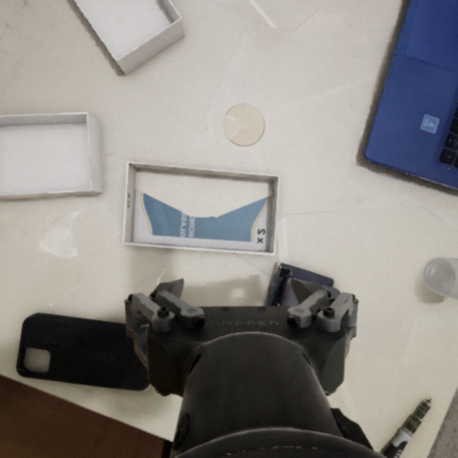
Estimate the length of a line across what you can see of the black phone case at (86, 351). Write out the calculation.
Actual size ≈ 7.4 cm
Opposite edges: (82, 384), (91, 319)
Apparent size = √((91 − 82)² + (384 − 319)²) = 66 px
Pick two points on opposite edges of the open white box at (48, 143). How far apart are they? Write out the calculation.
Actual size ≈ 8.8 cm
Opposite edges: (47, 113), (52, 196)
Apparent size = √((52 − 47)² + (196 − 113)²) = 83 px
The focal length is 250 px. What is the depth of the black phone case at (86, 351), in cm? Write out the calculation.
Depth = focal length × actual size / apparent size = 250 × 7.4 / 66 = 28.0 cm
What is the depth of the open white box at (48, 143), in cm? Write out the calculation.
Depth = focal length × actual size / apparent size = 250 × 8.8 / 83 = 26.5 cm
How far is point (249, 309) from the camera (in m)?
0.137
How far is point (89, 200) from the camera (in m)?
0.294
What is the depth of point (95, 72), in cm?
29.1
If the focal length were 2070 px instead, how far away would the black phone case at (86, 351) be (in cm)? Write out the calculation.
Depth = focal length × actual size / apparent size = 2070 × 7.4 / 66 = 232.1 cm
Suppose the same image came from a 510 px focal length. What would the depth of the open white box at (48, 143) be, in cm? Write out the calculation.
Depth = focal length × actual size / apparent size = 510 × 8.8 / 83 = 54.1 cm
